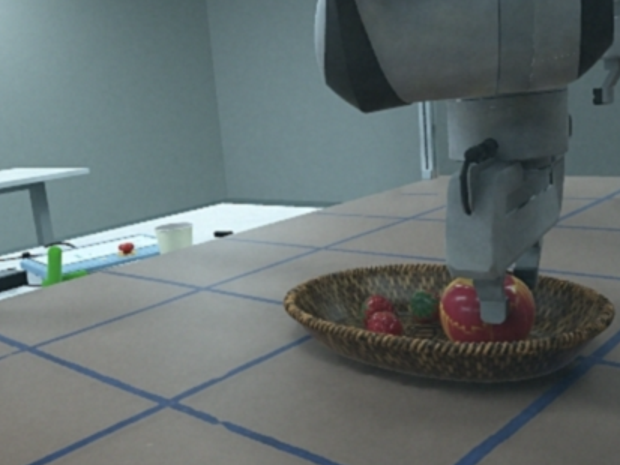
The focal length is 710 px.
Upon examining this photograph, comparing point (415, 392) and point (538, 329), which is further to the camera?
point (538, 329)

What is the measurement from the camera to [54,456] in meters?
0.48

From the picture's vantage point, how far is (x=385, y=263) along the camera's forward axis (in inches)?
37.40

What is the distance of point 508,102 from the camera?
1.694ft

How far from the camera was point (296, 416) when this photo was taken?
1.704ft

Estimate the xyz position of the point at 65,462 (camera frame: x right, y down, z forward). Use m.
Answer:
(-0.169, 0.159, 0.473)

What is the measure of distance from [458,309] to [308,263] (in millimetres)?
430

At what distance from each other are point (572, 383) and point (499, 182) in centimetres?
17.0

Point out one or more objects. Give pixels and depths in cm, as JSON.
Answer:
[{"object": "black rectangular box", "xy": [3, 281], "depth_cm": 130.8}]

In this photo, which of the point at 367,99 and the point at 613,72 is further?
the point at 613,72

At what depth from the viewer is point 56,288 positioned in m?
0.96

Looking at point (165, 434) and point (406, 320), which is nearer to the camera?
point (165, 434)

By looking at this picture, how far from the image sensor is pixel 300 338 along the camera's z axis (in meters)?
0.68

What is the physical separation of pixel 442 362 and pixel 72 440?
0.919 ft

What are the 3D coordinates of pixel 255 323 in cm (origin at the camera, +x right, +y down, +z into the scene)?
(-5.7, 9.6, 74.2)

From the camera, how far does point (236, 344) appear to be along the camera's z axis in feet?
2.24

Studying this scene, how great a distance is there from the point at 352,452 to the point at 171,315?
1.255ft

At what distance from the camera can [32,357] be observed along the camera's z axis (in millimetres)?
690
